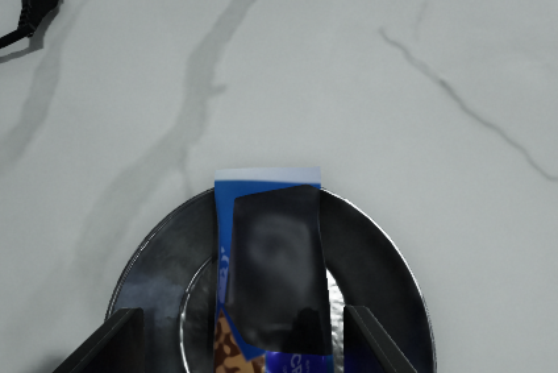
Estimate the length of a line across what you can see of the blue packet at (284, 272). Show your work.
Real size ≈ 4.3 cm
Edges: (217, 272), (326, 272)
Size in pixels = 326 − 217 = 109 px
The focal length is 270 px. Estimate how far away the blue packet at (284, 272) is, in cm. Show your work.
Distance = focal length × real size / size in pixels = 270 × 4.3 / 109 = 10.7 cm
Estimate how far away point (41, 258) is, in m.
0.145
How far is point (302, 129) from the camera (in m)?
0.168
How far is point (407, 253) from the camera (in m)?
0.144
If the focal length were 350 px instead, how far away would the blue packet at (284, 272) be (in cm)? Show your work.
Distance = focal length × real size / size in pixels = 350 × 4.3 / 109 = 13.8 cm
